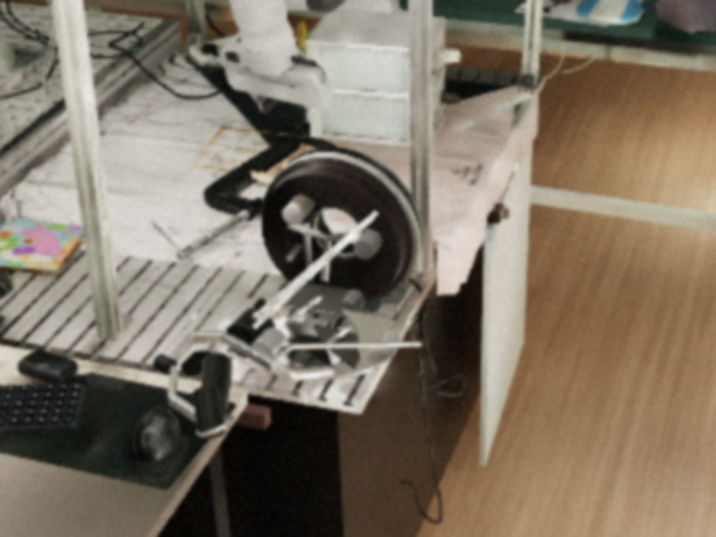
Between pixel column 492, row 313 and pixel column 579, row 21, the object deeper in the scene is pixel column 579, row 21.
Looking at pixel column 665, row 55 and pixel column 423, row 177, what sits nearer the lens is pixel column 423, row 177.
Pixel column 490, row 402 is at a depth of 2.67 m.
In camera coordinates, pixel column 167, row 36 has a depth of 2.91 m.
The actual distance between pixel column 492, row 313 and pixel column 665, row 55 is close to 0.86 m.
